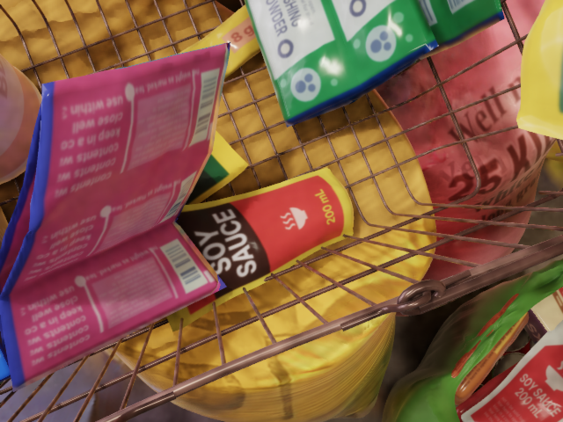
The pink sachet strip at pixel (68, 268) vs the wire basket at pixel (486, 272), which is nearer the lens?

Looks like the wire basket.

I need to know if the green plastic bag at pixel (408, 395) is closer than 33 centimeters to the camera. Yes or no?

no

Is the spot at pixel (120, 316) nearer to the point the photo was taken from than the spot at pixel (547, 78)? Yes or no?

no

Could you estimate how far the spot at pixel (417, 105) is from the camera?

Looks like 54.5 centimeters.

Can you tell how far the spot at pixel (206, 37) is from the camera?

Roughly 47.7 centimeters.

